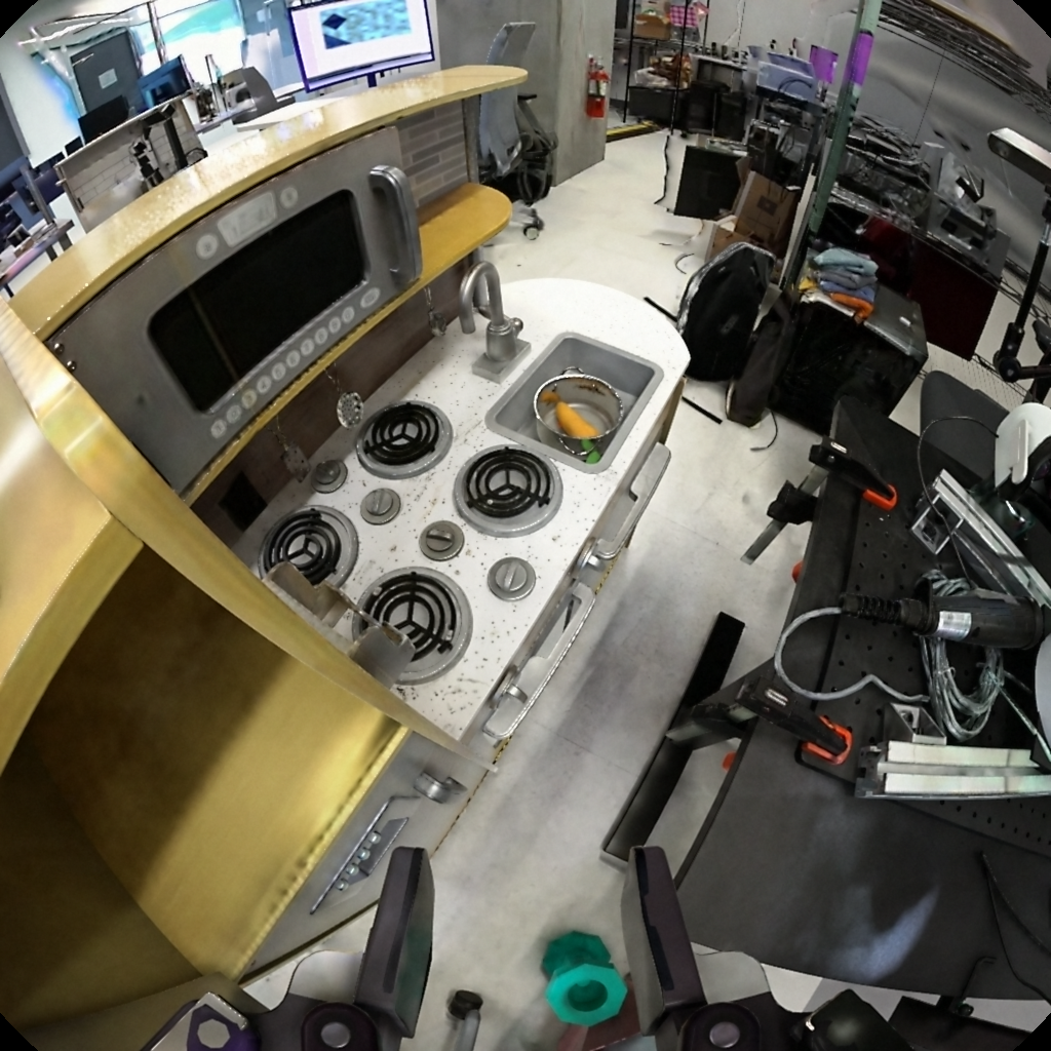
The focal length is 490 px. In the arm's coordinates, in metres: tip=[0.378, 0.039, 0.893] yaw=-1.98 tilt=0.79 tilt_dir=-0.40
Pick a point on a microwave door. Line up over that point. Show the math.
Microwave door: at (231, 290)
Where the gripper would land: (529, 798)
Gap right in the picture: about -0.206 m
Gap up in the picture: about 0.302 m
Picture right, in the arm's axes = (cos(yaw), sin(yaw)) = (cos(-1.98), sin(-1.98)) = (-0.398, -0.917)
Picture up, in the arm's axes = (-sin(yaw), cos(yaw)) = (0.917, -0.398)
Move = gap right * picture right + gap up * picture up = -0.206 * (-0.398, -0.917) + 0.302 * (0.917, -0.398) = (0.359, 0.069) m
Goal = tip + move = (0.378, 0.039) + (0.359, 0.069) = (0.737, 0.108) m
Length of the move = sqrt(0.359^2 + 0.069^2) = 0.366 m
Lined up to begin with (within 0.02 m)? 0.366 >= 0.02, so no
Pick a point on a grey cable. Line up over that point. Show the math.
Grey cable: at (945, 680)
Where the gripper would land: (529, 798)
Gap right in the picture: about 0.359 m
Gap up in the picture: about 0.057 m
Picture right, in the arm's axes = (cos(yaw), sin(yaw)) = (cos(-1.98), sin(-1.98)) = (-0.398, -0.917)
Picture up, in the arm's axes = (-sin(yaw), cos(yaw)) = (0.917, -0.398)
Move = gap right * picture right + gap up * picture up = 0.359 * (-0.398, -0.917) + 0.057 * (0.917, -0.398) = (-0.091, -0.352) m
Goal = tip + move = (0.378, 0.039) + (-0.091, -0.352) = (0.287, -0.313) m
Length of the move = sqrt((-0.091)^2 + (-0.352)^2) = 0.364 m
Lined up to begin with (within 0.02 m)? 0.364 >= 0.02, so no
